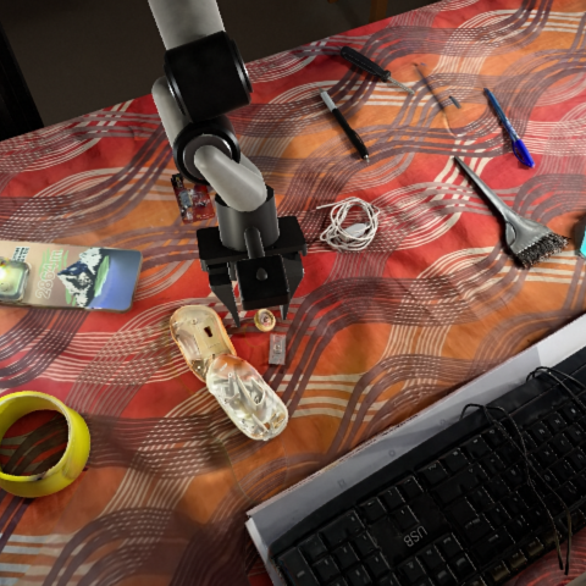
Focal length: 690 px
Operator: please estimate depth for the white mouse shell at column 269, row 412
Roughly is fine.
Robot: It's about 70 cm away.
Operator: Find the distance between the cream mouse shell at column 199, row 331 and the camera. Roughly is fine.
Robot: Looks like 75 cm.
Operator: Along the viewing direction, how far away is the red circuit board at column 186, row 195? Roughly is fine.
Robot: Its depth is about 83 cm.
